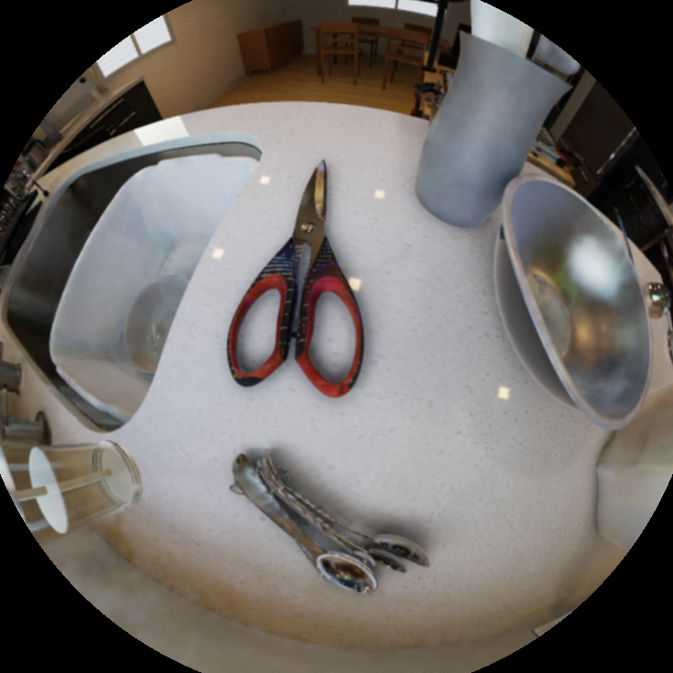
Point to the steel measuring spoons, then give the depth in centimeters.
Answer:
(337, 572), 12.4 centimeters

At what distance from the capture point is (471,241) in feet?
0.625

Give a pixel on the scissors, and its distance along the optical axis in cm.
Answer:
(326,275), 16.5 cm

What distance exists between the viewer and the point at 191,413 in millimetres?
156

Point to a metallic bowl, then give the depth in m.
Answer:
(604, 329), 0.143 m

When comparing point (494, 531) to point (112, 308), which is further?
point (112, 308)

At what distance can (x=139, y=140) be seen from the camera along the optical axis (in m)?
0.265

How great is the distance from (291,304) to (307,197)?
0.101 meters

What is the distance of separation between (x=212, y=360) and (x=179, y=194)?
376mm

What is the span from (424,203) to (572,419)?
0.798 ft

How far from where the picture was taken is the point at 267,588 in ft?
0.392

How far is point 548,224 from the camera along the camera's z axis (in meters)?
0.159

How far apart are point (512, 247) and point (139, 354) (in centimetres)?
49.6

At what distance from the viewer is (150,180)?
0.302 metres

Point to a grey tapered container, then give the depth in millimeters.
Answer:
(459, 178), 143 millimeters

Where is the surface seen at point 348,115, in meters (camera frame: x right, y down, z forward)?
(0.017, -0.297, 0.245)

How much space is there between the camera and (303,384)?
162 mm

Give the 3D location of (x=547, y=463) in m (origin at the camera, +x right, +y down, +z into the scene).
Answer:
(0.181, 0.109, 0.141)

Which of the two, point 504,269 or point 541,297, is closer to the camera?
point 504,269

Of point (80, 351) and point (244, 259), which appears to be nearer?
point (244, 259)

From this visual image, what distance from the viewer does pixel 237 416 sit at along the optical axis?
156 millimetres
